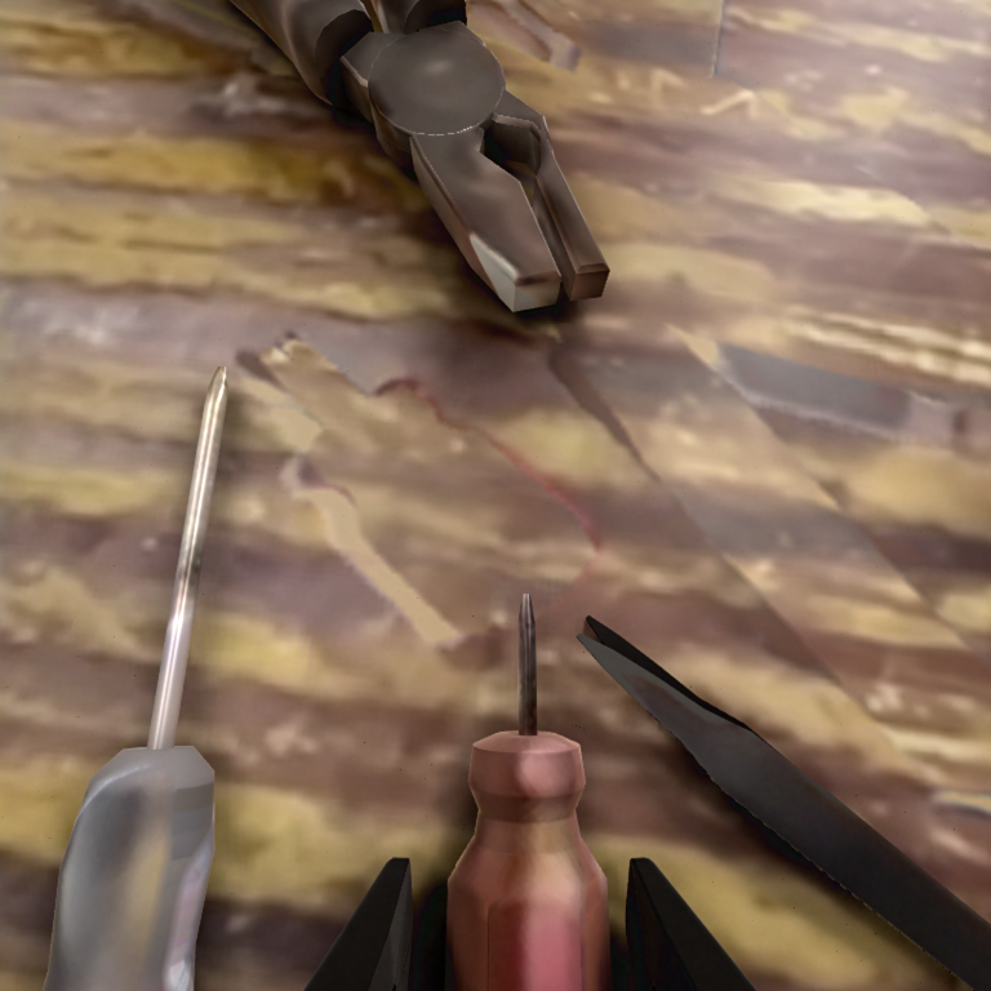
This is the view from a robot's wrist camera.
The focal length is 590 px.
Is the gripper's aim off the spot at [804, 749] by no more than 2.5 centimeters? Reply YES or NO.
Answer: NO
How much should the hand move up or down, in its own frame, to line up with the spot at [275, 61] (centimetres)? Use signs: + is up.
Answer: 14.5
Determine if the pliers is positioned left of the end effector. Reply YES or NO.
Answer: YES
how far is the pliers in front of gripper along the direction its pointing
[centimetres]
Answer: 7.0
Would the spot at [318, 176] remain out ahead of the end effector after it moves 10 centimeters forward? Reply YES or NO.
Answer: NO
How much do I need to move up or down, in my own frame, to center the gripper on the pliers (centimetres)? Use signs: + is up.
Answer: 13.3
